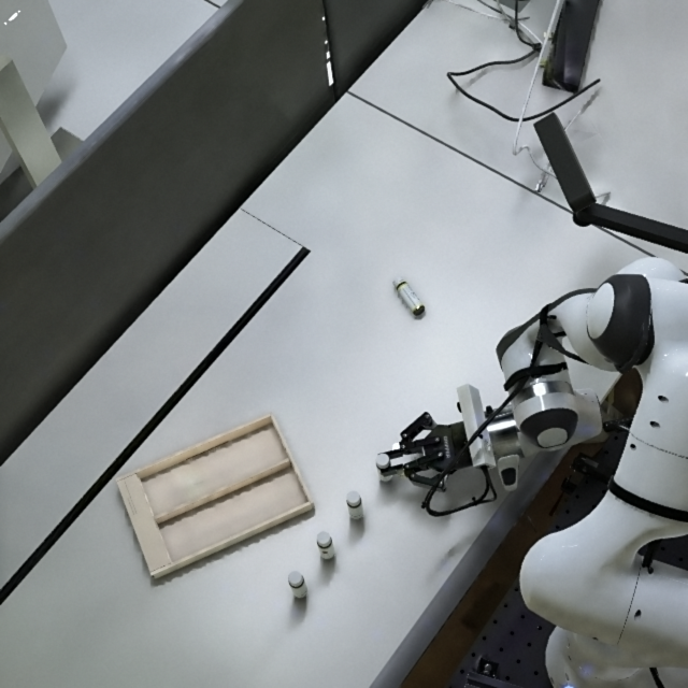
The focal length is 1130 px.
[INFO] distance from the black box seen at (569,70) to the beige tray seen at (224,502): 1.09 meters
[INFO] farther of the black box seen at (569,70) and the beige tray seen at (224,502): The black box
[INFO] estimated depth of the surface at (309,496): 1.86 meters
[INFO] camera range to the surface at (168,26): 2.41 meters
